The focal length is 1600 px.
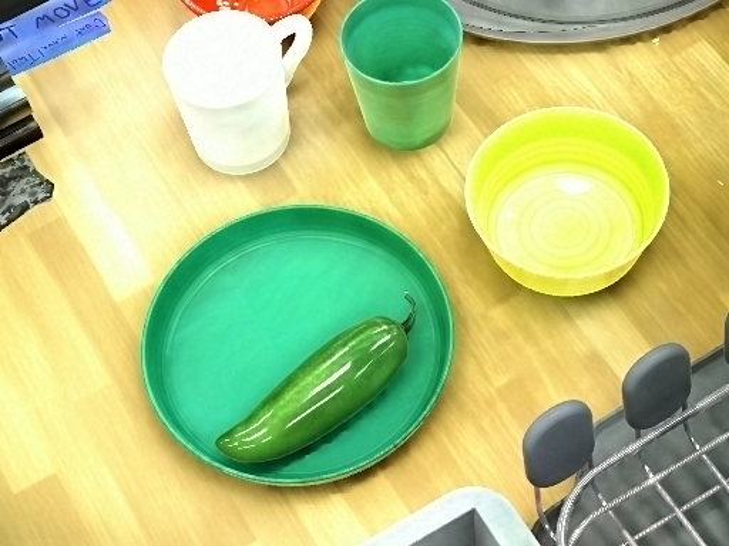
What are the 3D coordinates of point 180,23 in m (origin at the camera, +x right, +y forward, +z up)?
(-0.126, 1.096, 0.171)

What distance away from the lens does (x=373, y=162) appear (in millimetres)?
1025

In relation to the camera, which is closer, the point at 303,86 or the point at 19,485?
the point at 19,485

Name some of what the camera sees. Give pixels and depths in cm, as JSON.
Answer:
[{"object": "green chilli pepper", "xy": [271, 424], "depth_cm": 89.6}, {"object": "yellow bowl", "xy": [575, 236], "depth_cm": 97.9}, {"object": "drying rack", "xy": [557, 454], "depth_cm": 79.4}, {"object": "green cup", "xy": [396, 44], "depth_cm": 102.5}, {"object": "white mug", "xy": [247, 78], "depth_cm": 104.0}]

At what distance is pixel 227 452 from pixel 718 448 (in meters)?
0.272

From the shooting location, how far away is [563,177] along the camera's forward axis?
3.296ft

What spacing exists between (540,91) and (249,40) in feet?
0.629

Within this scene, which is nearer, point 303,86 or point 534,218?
point 534,218

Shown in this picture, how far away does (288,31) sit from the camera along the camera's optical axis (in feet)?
3.255

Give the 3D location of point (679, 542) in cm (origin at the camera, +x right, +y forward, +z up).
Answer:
(16.8, 85.2, -14.3)

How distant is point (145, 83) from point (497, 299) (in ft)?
0.945

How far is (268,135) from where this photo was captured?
1001mm

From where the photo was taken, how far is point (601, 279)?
0.932 metres

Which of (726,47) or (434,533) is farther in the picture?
(726,47)

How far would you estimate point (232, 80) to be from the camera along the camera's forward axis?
41.01 inches

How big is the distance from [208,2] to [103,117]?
10.9 cm

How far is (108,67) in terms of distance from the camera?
1082 mm

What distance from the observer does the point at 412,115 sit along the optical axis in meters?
0.984
